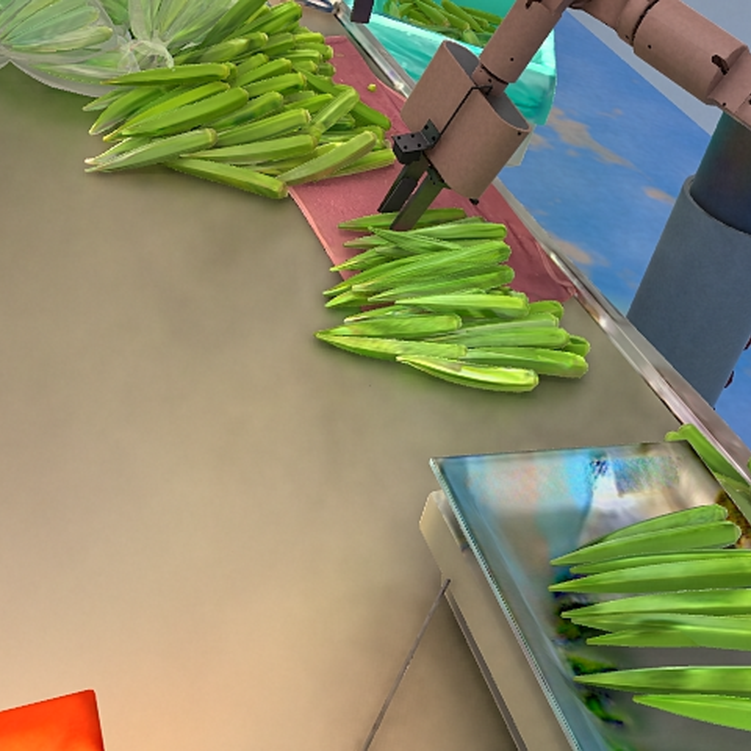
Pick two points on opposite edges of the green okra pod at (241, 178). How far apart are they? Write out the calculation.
Physical span ≈ 13.0 cm
Edges: (174, 159), (289, 192)
Span in pixels = √((289 − 174)² + (192 − 159)²) = 120 px
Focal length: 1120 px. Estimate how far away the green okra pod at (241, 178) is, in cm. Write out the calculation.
Distance = focal length × physical span ÷ span in pixels = 1120 × 13.0 ÷ 120 = 121.3 cm
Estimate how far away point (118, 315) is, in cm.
101.4
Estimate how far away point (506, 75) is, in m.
1.147
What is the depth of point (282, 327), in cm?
107.3
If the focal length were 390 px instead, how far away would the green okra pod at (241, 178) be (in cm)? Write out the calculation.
Distance = focal length × physical span ÷ span in pixels = 390 × 13.0 ÷ 120 = 42.2 cm
